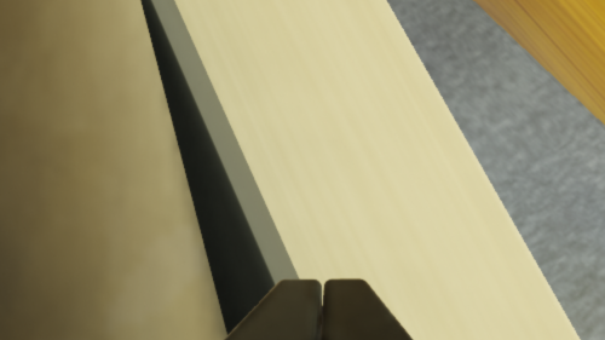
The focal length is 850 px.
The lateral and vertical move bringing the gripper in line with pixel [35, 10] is 41 mm left and 21 mm up.
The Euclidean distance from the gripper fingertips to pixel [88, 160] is 55 mm.
